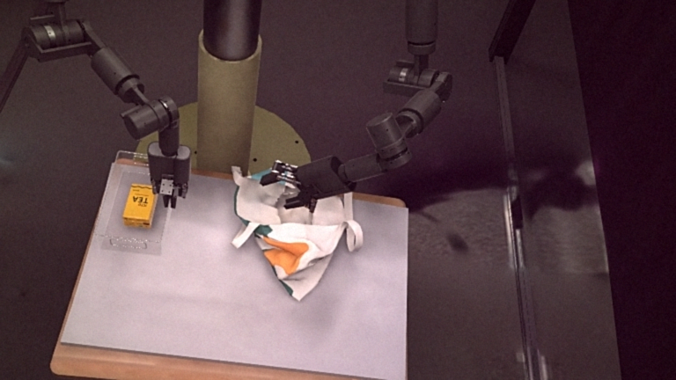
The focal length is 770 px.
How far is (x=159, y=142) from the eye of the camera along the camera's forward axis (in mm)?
1710

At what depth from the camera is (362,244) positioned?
6.317ft

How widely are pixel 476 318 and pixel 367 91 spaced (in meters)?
1.088

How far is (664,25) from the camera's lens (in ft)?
9.119

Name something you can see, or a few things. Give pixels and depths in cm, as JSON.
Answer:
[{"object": "yellow drink carton", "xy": [142, 195], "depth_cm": 193.1}]

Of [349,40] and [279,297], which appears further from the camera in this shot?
[349,40]

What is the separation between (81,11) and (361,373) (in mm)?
2194

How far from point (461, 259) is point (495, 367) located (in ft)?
1.384

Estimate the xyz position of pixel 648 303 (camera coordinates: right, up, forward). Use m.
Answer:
(1.020, -0.375, 2.546)

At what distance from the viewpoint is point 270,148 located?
2.535 metres

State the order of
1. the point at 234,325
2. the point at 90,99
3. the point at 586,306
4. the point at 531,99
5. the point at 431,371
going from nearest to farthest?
the point at 234,325, the point at 431,371, the point at 586,306, the point at 90,99, the point at 531,99

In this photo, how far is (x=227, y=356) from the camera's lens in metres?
1.775

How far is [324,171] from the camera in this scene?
1633 millimetres

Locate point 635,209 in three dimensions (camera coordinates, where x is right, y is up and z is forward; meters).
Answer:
(1.064, -0.071, 2.773)

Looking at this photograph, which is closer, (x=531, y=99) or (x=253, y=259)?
(x=253, y=259)

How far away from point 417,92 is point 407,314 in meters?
1.163

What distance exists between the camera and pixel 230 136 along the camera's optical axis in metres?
2.122

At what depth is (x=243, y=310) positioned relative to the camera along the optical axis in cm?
184.9
